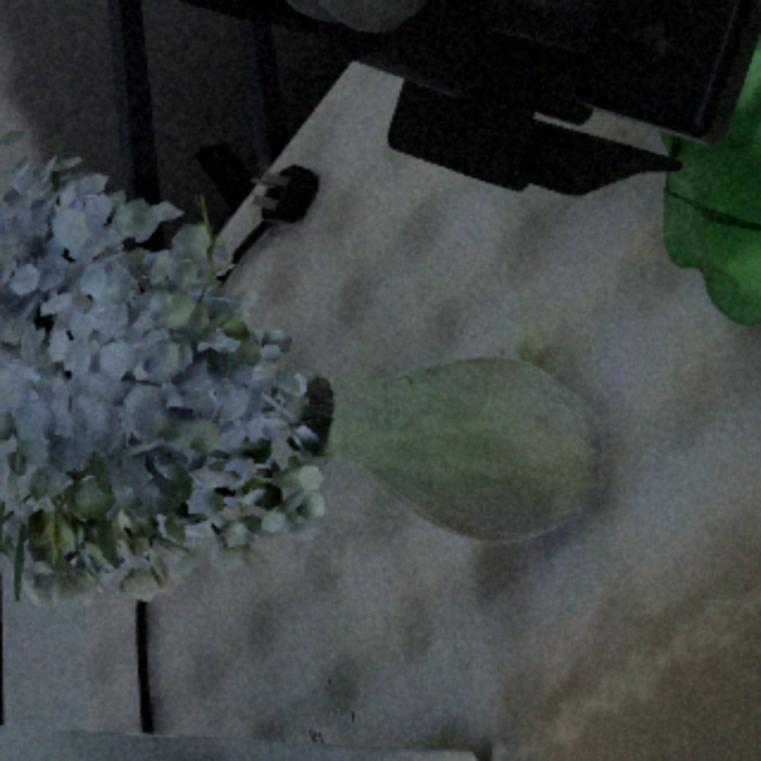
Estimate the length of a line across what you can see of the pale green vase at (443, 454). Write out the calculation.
True span ≈ 11.6 cm
Opposite edges: (351, 463), (598, 439)
Apparent span = √((598 - 351)² + (463 - 439)²) = 248 px
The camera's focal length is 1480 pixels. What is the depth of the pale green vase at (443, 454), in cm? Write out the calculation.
Depth = focal length · true span / apparent span = 1480 · 11.6 / 248 = 69.2 cm
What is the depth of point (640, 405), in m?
0.670
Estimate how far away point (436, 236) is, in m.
0.836
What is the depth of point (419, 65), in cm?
45.0
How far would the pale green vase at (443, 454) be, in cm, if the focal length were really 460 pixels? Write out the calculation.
Depth = focal length · true span / apparent span = 460 · 11.6 / 248 = 21.5 cm
